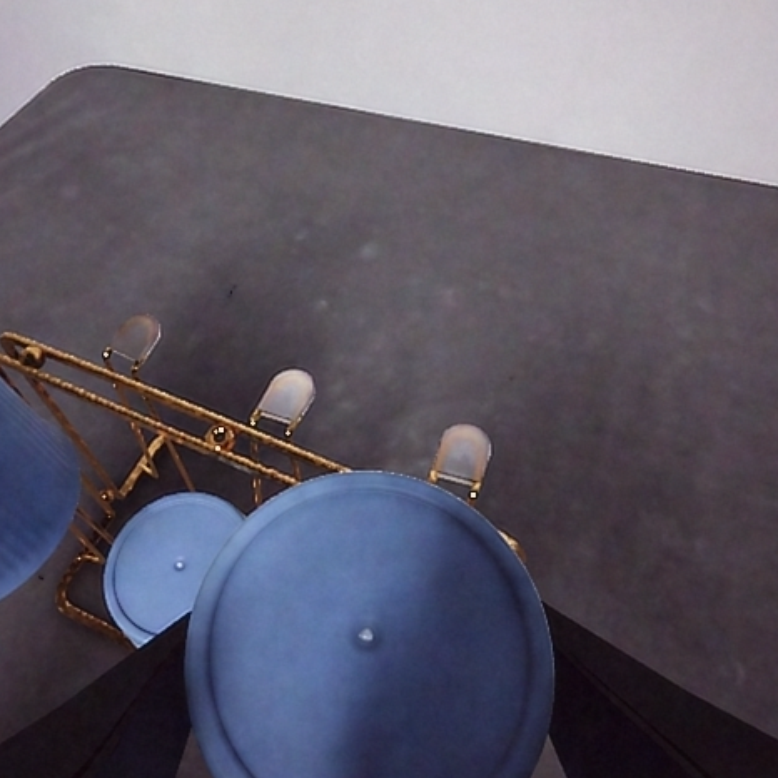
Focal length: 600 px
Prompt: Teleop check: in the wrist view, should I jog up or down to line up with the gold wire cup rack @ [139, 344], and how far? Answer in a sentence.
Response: Move 1.2 inches up.

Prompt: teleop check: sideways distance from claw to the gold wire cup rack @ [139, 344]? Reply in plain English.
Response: For the gold wire cup rack @ [139, 344]: 4.0 inches to the left.

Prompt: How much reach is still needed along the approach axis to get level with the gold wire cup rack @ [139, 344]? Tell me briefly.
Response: 6.9 inches more.

